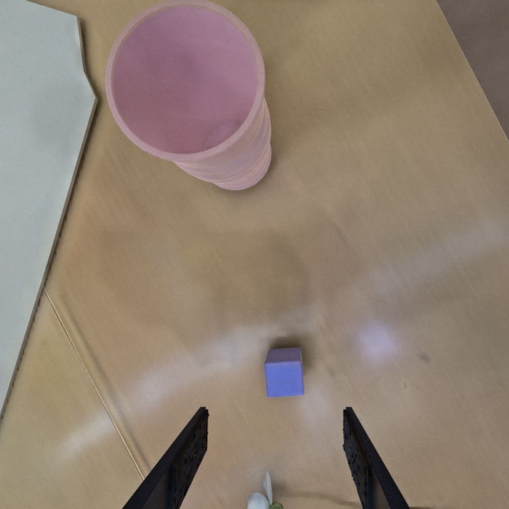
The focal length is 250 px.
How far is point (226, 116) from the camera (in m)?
0.212
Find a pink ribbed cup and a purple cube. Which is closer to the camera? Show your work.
Pink ribbed cup: at (187, 94), depth ≈ 17.4 cm
Purple cube: at (285, 377), depth ≈ 19.8 cm
Depths: 17.4 < 19.8
Closer to the camera: pink ribbed cup
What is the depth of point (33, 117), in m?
0.226
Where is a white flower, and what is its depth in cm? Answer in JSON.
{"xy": [258, 498], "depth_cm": 21.2}
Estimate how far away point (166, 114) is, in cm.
16.7
